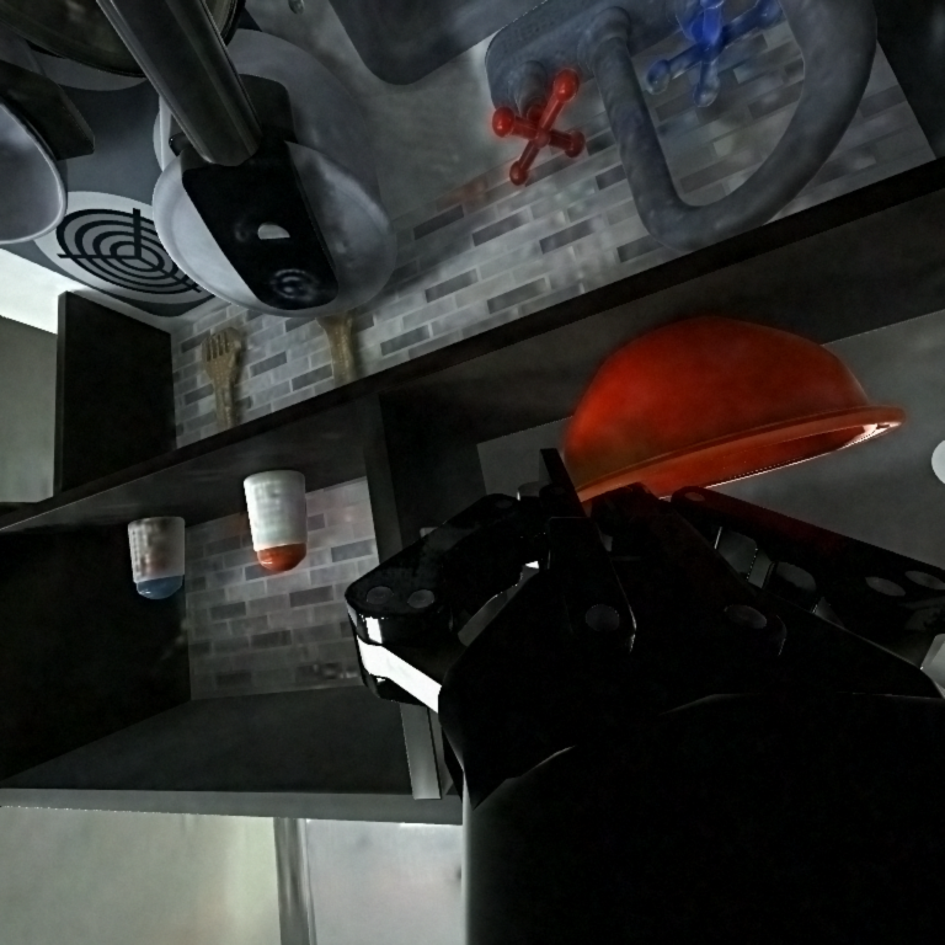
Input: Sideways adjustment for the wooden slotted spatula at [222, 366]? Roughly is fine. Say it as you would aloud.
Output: Left twenty-eight centimetres
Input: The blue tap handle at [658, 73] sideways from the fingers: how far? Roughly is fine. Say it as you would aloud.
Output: Right six centimetres
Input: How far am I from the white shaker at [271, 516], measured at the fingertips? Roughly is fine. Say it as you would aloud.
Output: Seventeen centimetres
